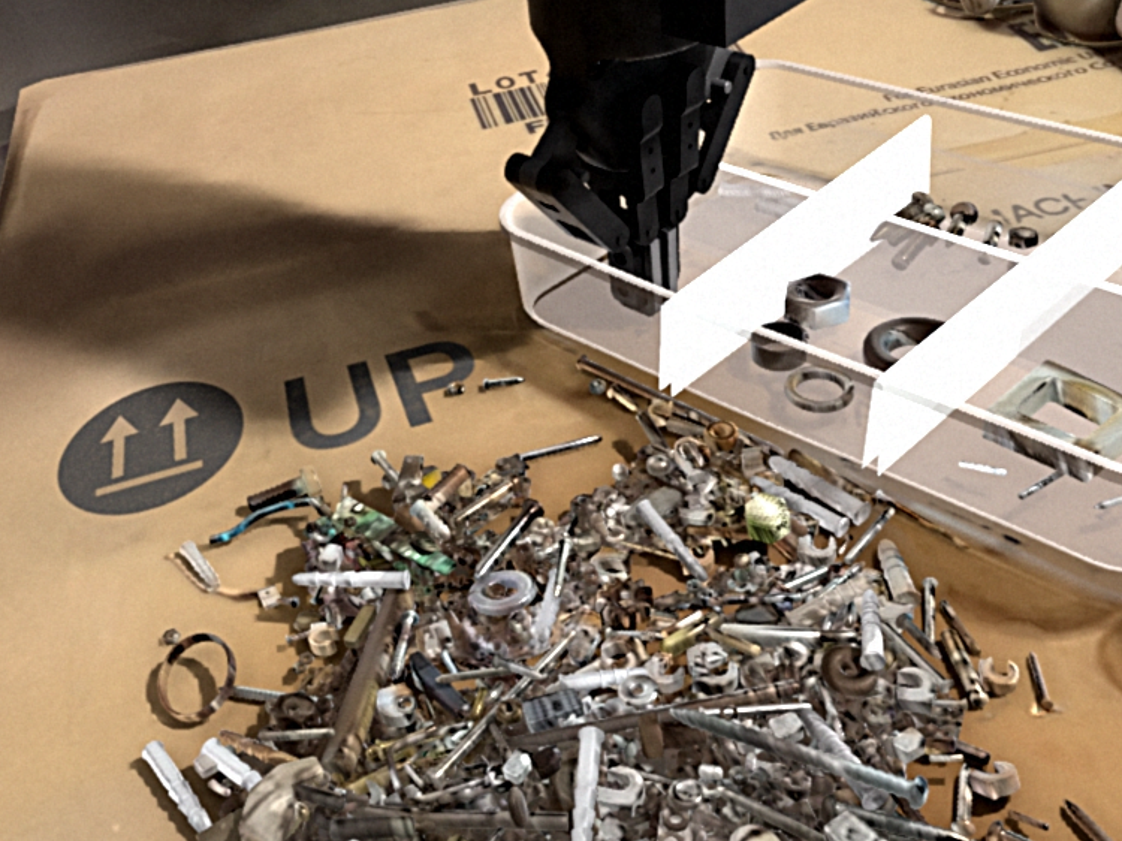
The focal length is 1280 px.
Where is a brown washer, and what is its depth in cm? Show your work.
Location: (835, 680)
Endpoints: (829, 648), (864, 694)
Size in pixels = √((864 - 829)² + (694 - 648)²) = 58 px
Physical size ≈ 1.7 cm
Distance = focal length × physical size / size in pixels = 1280 × 1.7 / 58 = 37.5 cm
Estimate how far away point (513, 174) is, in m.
0.476
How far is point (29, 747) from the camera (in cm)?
41.5
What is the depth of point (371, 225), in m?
0.660
